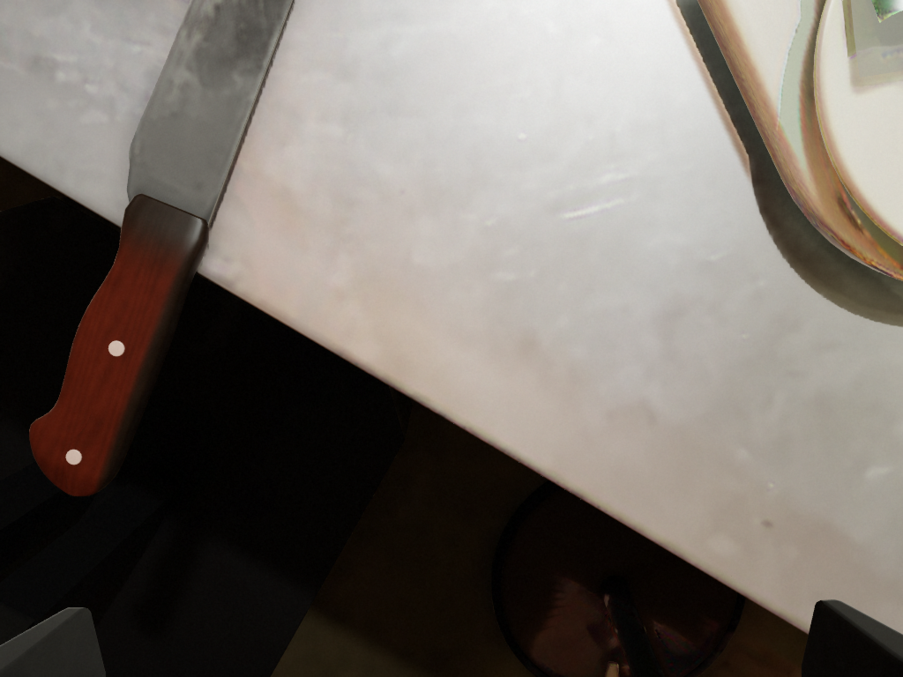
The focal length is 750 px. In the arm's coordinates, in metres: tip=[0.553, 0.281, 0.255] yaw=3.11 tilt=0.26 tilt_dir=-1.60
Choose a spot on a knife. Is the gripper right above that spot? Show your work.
Knife: at (209, 74)
Spot straight below the gripper: (451, 379)
Offset right in the picture ≈ -0.088 m
Offset up in the picture ≈ 0.115 m
Picture right, in the arm's axes = (cos(yaw), sin(yaw)) = (cos(3.11), sin(3.11)) = (-1.000, 0.032)
Picture up, in the arm's axes = (-sin(yaw), cos(yaw)) = (-0.032, -1.000)
Move = offset right × picture right + offset up × picture up = -0.088 × (-1.000, 0.032) + 0.115 × (-0.032, -1.000) = (0.084, -0.118) m
New position = tip + move = (0.553, 0.281) + (0.084, -0.118) = (0.637, 0.163) m
Distance to move = √(0.084² + (-0.118)²) = 0.145 m
Lined up (within 0.02 m)? 0.145 ≥ 0.02, so no
